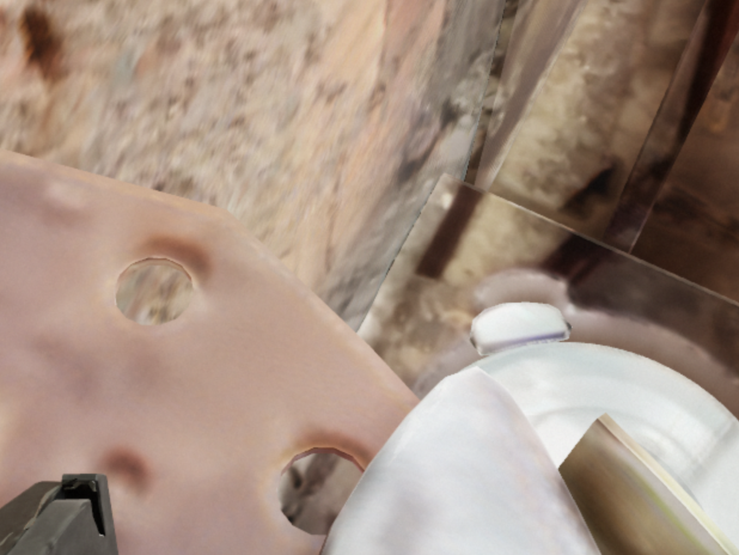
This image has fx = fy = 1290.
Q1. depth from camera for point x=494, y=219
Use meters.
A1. 1.32

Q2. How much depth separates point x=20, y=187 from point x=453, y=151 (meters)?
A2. 1.20

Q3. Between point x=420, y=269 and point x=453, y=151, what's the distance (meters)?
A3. 0.15

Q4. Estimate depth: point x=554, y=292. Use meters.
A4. 1.29

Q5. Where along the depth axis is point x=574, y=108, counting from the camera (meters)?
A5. 1.83

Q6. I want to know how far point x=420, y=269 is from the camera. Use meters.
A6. 1.29

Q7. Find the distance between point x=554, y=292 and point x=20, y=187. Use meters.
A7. 1.16

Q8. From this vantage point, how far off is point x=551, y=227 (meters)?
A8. 1.32

